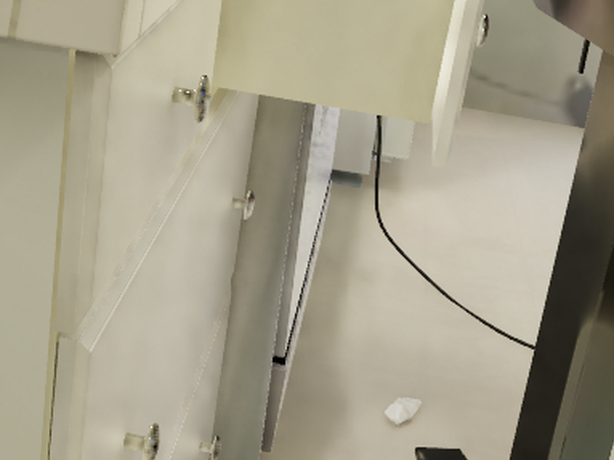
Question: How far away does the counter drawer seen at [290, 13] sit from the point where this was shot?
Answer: Around 0.95 meters.

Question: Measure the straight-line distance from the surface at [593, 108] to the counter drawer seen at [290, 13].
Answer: Around 0.44 meters.

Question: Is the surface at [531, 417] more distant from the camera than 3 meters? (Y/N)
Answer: N.

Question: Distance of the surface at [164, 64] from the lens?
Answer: Around 0.70 meters.

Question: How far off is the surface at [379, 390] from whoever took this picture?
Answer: Around 2.04 meters.

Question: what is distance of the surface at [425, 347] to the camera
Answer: Around 2.22 meters.

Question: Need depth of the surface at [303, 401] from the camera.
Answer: Around 1.96 meters.

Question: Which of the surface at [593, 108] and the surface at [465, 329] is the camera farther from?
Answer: The surface at [465, 329].

